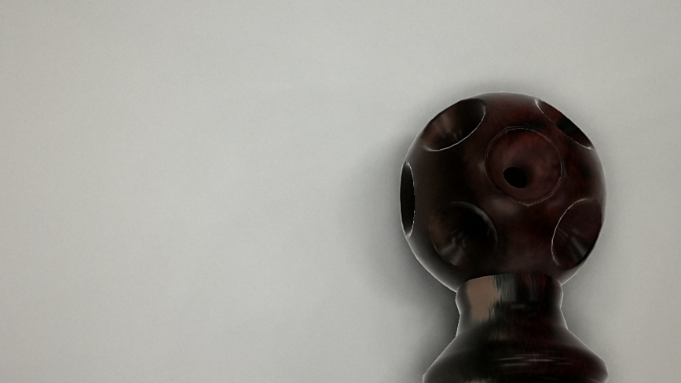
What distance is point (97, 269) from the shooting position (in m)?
0.32

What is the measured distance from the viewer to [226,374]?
0.31 meters

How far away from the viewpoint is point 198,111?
32.7cm

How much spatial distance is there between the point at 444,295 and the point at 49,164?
6.5 centimetres

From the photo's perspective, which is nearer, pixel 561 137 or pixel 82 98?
pixel 561 137

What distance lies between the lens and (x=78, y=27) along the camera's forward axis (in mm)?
329

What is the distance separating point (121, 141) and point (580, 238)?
7.4 cm

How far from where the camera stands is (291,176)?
1.067 feet

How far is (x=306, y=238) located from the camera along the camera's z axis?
1.057 feet

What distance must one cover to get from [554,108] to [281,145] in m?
0.04

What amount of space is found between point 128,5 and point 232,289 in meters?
0.05

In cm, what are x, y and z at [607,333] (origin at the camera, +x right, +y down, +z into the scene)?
(4.2, 2.2, 32.4)

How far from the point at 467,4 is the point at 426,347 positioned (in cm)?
6.0

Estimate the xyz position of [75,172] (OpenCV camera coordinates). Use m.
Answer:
(-0.042, -0.003, 0.320)

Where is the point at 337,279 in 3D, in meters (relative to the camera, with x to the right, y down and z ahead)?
(0.000, 0.014, 0.321)

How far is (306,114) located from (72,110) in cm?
3.7

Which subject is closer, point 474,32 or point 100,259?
point 100,259

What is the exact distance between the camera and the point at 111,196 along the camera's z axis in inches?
12.59

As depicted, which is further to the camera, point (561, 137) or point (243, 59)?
point (243, 59)

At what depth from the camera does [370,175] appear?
1.074ft

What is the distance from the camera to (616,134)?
0.34 metres
